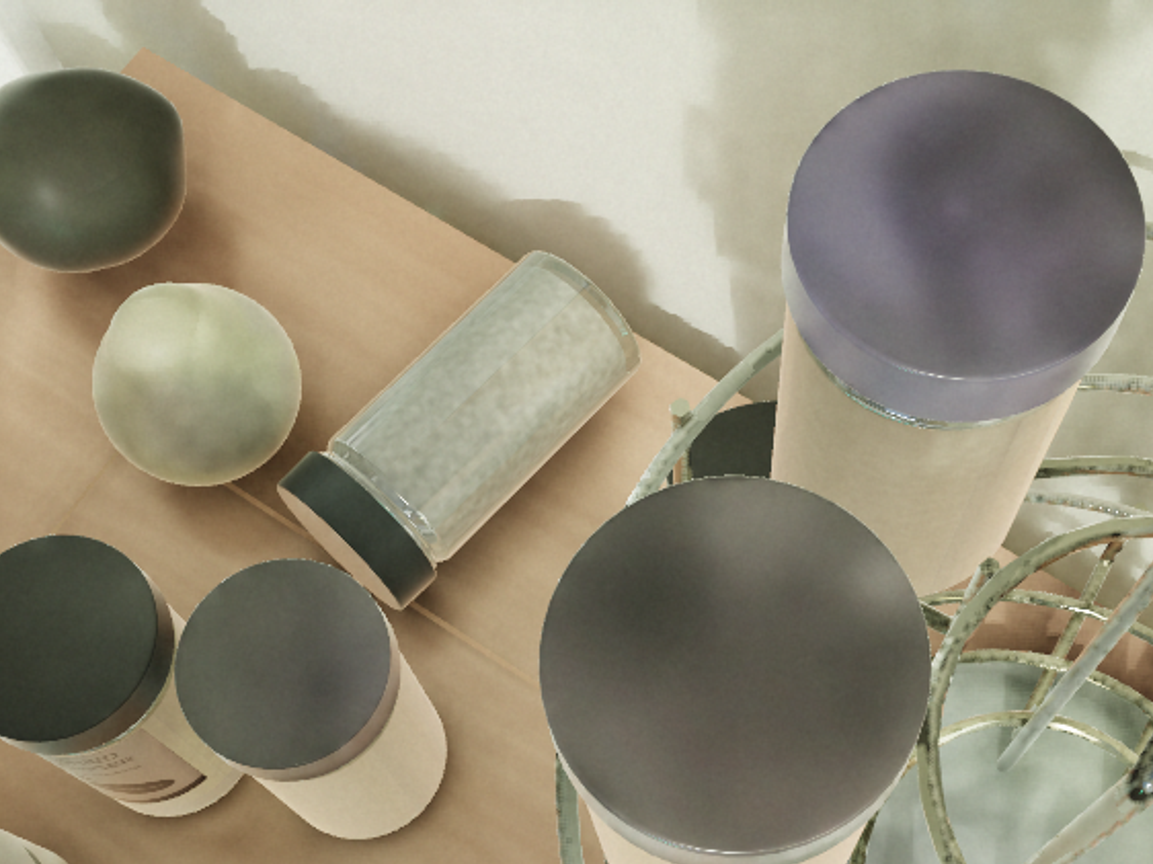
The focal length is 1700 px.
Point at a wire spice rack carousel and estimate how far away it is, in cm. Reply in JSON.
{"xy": [1080, 842], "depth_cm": 18.9}
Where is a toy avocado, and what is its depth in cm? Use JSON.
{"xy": [95, 175], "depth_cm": 43.4}
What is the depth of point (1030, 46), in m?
0.287
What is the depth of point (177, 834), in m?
0.421
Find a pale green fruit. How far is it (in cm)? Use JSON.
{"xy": [204, 351], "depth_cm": 40.3}
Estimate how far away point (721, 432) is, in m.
0.348
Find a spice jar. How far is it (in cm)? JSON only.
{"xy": [40, 639], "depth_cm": 34.4}
